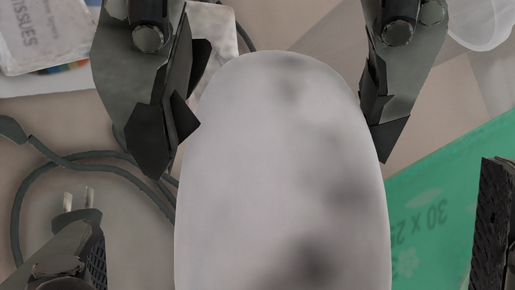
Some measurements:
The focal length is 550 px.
| end effector to the spot at (338,77) axial | 3.5 cm |
| fingertip distance (the spot at (422,183)) | 29.1 cm |
| left/right shift for the spot at (287,53) | 0.3 cm right |
| the spot at (287,53) distance to camera | 17.7 cm |
| TCP correction for the spot at (338,77) | 1.8 cm right, 3.7 cm up |
| Up/down to aim the gripper at the spot at (287,53) (camera frame) | up |
